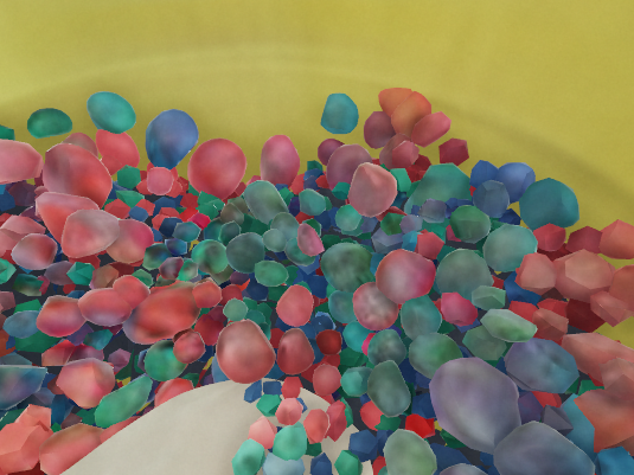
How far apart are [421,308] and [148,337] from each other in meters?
0.05

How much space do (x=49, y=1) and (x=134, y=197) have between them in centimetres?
4.3

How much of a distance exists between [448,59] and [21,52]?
92 mm

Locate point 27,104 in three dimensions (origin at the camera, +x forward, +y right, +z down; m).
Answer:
(0.080, -0.064, -0.029)

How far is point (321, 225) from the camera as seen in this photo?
0.257 ft

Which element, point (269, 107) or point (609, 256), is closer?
point (609, 256)

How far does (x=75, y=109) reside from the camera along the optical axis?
84 millimetres

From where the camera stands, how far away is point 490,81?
0.07 metres

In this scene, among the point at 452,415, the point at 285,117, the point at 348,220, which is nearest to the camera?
the point at 452,415

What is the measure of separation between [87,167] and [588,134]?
9.8 cm

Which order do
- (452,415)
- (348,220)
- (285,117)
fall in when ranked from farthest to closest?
(285,117) → (348,220) → (452,415)

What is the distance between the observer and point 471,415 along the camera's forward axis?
46mm

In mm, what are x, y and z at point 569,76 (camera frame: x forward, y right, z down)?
(60, 45, -29)

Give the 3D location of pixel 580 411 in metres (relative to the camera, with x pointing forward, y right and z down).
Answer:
(0.046, 0.038, 0.025)

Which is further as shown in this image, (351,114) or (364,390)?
(351,114)

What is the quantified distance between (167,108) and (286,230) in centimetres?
4.8

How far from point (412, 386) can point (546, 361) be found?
0.075 ft

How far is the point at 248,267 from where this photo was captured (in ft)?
0.24

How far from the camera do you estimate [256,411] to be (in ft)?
0.20

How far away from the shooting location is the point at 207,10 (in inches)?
3.27

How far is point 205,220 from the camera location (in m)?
0.08

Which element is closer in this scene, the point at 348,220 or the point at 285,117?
the point at 348,220

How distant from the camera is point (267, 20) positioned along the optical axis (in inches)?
3.28
